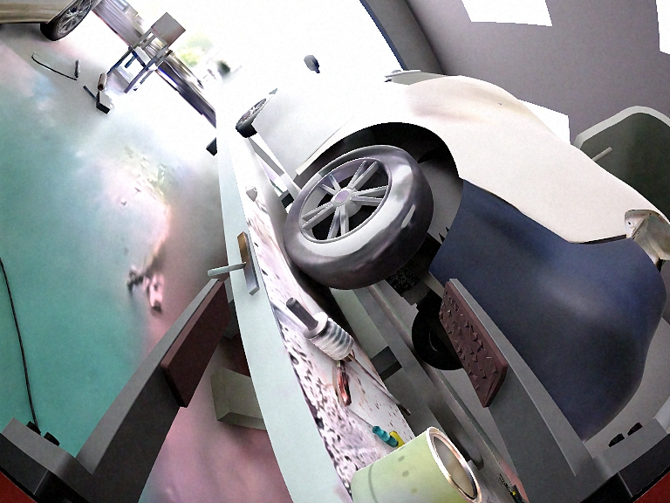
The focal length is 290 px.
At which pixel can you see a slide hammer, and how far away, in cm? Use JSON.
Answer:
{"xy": [331, 337], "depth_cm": 67.7}

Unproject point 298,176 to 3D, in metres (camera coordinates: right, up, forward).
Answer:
(-0.183, 0.378, 1.450)

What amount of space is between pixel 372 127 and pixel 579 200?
109.3cm

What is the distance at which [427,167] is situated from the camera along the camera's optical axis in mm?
1152

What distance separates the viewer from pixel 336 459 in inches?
15.86

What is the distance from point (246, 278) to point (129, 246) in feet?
2.533

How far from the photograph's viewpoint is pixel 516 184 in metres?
0.689

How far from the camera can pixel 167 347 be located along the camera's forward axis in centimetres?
7.6

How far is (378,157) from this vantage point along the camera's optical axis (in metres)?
1.082

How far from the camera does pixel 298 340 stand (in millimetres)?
655

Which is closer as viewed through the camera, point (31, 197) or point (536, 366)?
point (536, 366)

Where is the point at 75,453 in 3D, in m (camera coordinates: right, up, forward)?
(-0.601, -0.467, 0.370)

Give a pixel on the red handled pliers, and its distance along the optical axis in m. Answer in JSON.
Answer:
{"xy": [342, 387], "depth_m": 0.615}

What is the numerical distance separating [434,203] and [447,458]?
83.1 cm

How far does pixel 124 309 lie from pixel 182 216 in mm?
1051

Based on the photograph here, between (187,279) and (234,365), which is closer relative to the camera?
(234,365)

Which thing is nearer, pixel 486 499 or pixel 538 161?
pixel 538 161

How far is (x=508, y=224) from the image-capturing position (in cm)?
63.6

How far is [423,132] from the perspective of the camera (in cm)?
131.0
